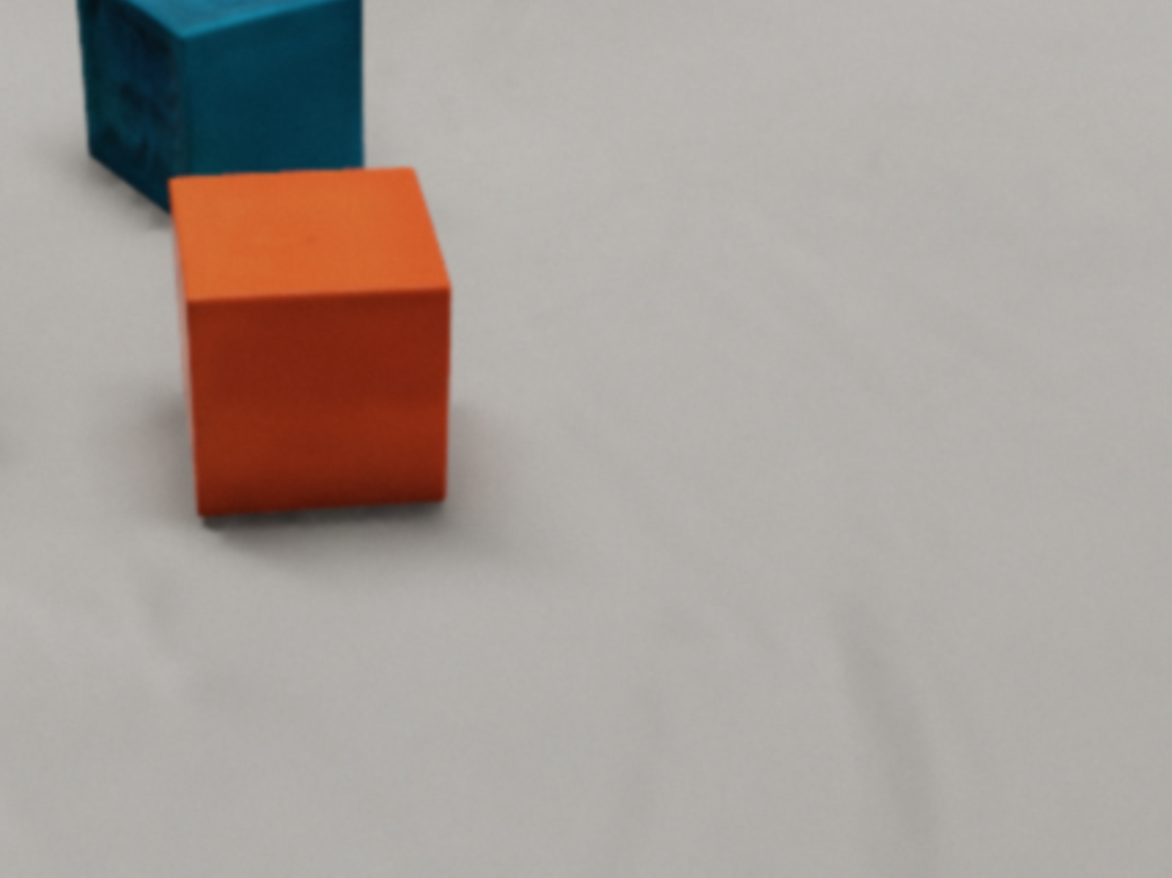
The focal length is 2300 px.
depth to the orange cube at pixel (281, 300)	46.2 centimetres
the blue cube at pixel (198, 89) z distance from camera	56.7 centimetres
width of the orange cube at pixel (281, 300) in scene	5.7 centimetres
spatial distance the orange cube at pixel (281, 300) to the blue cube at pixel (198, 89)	12.7 centimetres
